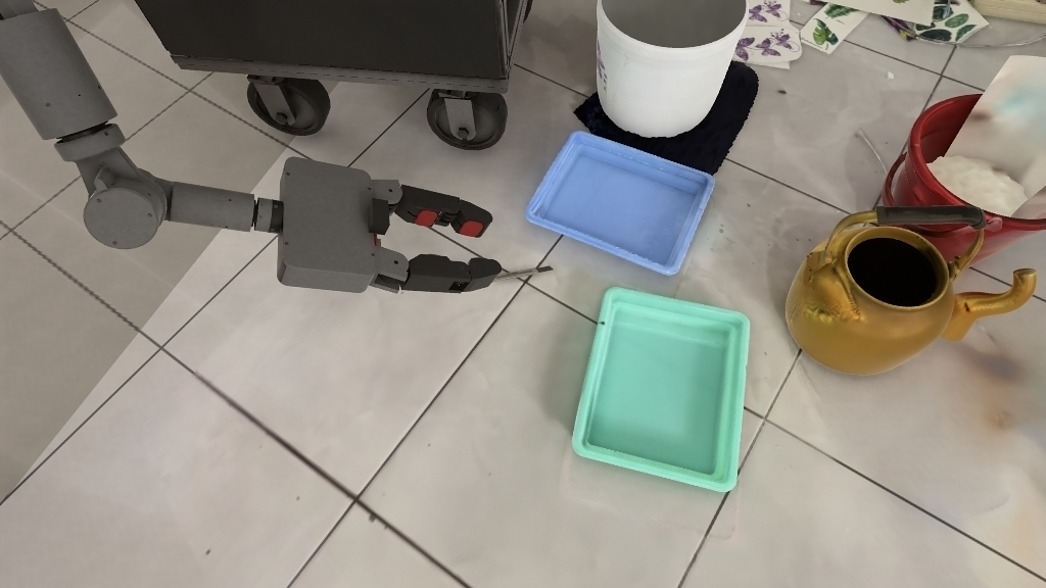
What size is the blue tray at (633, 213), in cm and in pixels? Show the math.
True size ≈ 26.8 cm
Edge pixels: (548, 170), (696, 228)
Apparent size = √((696 − 548)² + (228 − 170)²) = 159 px
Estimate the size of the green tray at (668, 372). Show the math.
True size ≈ 21.9 cm
Edge pixels: (586, 372), (743, 404)
Apparent size = √((743 − 586)² + (404 − 372)²) = 160 px
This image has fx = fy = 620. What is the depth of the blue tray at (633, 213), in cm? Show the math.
Depth = focal length × true size / apparent size = 620 × 26.8 / 159 = 104.5 cm
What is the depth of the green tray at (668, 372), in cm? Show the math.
Depth = focal length × true size / apparent size = 620 × 21.9 / 160 = 84.9 cm
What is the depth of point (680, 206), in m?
1.063
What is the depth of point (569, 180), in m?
1.101
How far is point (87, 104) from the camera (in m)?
0.608
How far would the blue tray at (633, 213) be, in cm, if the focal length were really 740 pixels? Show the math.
Depth = focal length × true size / apparent size = 740 × 26.8 / 159 = 124.7 cm
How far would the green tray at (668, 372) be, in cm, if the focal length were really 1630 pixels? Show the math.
Depth = focal length × true size / apparent size = 1630 × 21.9 / 160 = 223.1 cm
